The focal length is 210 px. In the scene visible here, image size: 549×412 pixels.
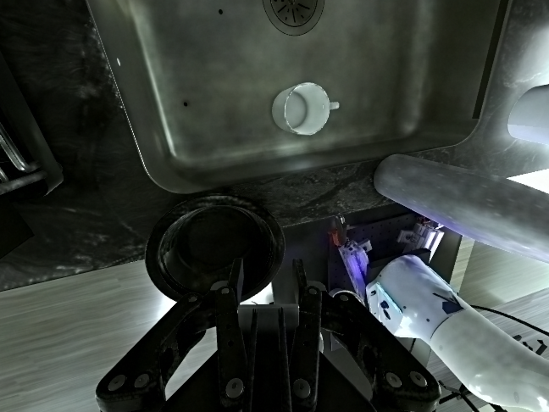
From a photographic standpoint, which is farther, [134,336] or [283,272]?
[134,336]

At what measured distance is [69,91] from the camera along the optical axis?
202 millimetres

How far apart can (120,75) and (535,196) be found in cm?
42.2

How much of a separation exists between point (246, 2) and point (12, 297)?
1.778 m

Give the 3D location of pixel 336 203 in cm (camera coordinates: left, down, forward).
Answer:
(-10.2, -0.8, 34.2)

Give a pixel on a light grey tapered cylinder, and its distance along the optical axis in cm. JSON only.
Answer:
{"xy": [454, 206], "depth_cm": 22.2}

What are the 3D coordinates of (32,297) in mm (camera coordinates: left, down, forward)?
(1322, 494, 1160)

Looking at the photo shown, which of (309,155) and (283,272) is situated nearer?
(309,155)

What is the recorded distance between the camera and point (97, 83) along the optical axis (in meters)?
0.205

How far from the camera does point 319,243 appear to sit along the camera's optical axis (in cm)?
53.2

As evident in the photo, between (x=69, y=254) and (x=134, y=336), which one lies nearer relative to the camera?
(x=69, y=254)

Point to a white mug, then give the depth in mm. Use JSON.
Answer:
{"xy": [306, 113], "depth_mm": 401}

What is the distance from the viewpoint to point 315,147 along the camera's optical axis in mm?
429

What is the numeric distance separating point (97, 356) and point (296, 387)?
78.85 inches

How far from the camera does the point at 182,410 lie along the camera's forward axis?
82 mm

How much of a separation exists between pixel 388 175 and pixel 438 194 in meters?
0.077

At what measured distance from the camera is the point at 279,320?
0.099 m

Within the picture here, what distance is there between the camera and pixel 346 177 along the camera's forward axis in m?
0.326

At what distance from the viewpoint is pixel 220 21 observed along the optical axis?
31.5 centimetres
